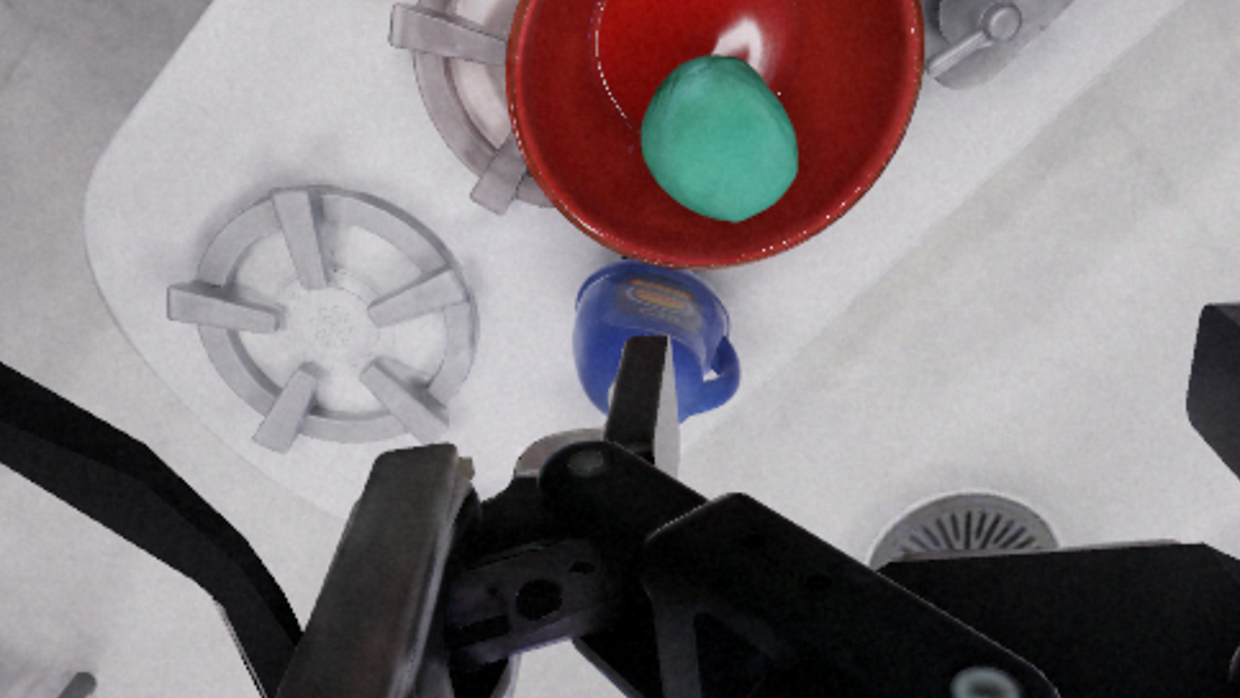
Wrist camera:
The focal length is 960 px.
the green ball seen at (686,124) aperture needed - 7 cm
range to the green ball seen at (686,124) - 36 cm
